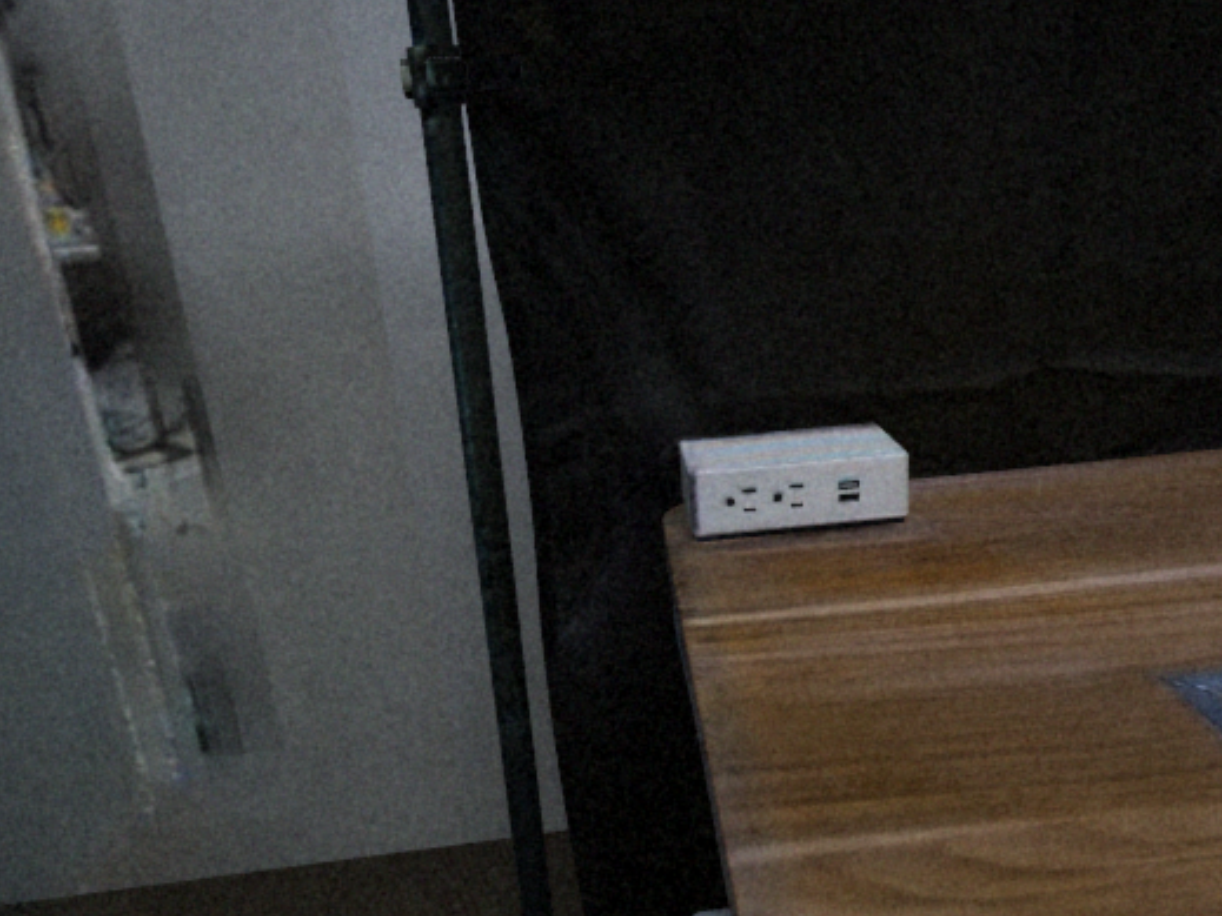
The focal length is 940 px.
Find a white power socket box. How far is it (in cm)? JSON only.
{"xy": [844, 495], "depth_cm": 59.6}
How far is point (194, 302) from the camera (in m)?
1.26
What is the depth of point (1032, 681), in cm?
43.4
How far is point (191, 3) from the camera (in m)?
1.15
